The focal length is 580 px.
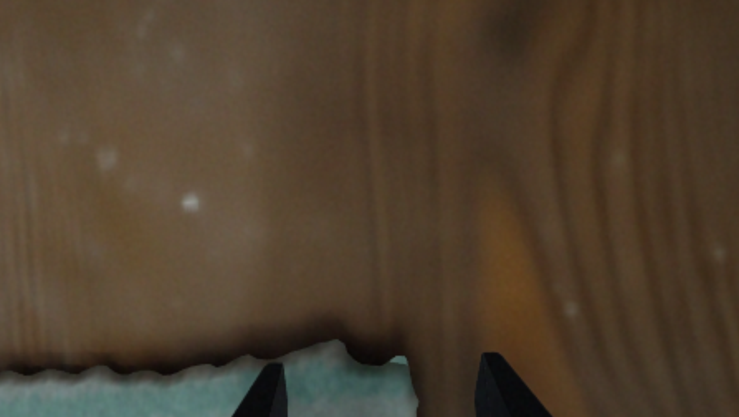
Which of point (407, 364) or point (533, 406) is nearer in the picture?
point (533, 406)

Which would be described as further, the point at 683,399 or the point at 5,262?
the point at 5,262

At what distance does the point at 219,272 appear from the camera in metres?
0.15

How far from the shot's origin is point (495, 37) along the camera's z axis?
13.5 centimetres

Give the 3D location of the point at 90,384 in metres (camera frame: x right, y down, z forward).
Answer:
(-0.071, 0.045, 0.146)

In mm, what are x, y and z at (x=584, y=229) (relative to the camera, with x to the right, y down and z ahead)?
(48, 5, 131)

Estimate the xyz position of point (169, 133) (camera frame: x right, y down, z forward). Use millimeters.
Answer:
(-51, -19, 148)

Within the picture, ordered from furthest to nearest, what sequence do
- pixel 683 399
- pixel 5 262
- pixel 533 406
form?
pixel 5 262, pixel 683 399, pixel 533 406

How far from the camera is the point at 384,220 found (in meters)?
0.14

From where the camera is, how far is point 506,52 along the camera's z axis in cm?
13.4

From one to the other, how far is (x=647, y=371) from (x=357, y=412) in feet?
0.21

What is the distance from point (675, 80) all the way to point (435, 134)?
0.05 meters

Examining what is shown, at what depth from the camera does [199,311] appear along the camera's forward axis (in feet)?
0.48

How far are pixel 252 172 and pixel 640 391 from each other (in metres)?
0.10

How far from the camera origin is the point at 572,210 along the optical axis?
132mm

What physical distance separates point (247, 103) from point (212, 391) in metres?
0.07

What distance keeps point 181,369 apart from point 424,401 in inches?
2.44

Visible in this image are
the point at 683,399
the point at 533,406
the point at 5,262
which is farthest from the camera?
the point at 5,262

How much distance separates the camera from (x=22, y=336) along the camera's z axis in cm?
15.5

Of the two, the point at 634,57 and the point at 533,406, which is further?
the point at 634,57

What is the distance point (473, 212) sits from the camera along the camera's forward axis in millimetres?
135

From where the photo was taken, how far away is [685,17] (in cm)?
12.8

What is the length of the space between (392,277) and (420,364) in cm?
2.2
